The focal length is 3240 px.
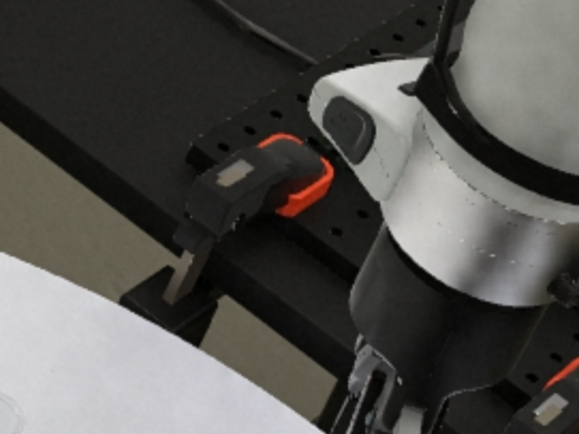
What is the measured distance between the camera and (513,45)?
1.22 meters

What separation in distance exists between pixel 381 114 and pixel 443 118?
4.6cm

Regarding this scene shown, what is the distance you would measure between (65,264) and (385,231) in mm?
1550

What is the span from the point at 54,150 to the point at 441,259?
44.8cm

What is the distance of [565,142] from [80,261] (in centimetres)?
164.5

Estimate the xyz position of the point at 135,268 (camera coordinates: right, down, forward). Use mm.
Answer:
(-136, 45, 2872)

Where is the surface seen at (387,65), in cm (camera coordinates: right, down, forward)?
(4.1, -6.3, 134.4)

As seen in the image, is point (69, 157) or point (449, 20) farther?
point (69, 157)

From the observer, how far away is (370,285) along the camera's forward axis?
1317mm

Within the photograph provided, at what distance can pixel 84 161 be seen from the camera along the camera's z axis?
167.3 centimetres

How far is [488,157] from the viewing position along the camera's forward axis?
4.087 feet

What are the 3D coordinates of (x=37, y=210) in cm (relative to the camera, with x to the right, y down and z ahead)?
(-22.5, -0.6, 288.4)

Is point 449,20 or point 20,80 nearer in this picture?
point 449,20

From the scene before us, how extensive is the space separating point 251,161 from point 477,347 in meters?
0.34

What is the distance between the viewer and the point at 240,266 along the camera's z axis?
1.64 m

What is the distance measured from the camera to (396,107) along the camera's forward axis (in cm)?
130.5

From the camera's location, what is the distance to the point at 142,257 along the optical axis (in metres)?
2.89

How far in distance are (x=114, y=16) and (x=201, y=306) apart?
0.665ft

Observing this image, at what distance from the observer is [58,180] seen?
292.8cm

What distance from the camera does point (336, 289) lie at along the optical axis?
65.19 inches
